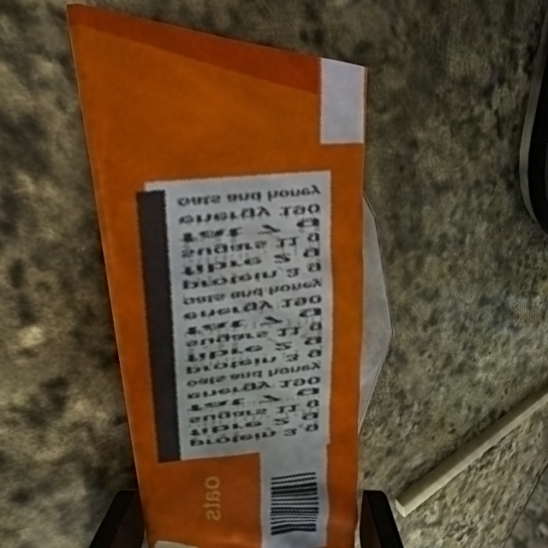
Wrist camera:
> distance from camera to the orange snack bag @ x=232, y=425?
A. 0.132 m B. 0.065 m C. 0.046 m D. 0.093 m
D
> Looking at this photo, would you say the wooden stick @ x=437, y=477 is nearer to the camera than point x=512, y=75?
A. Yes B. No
B
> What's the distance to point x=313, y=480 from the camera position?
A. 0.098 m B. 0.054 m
A
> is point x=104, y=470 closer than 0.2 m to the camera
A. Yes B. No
A
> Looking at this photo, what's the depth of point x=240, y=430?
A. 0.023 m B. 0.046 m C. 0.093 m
C
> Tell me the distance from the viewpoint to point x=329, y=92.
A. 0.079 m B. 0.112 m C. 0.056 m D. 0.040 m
A
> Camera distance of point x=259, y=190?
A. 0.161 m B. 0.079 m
B
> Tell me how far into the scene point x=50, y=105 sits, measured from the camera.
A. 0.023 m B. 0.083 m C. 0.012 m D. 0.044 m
B
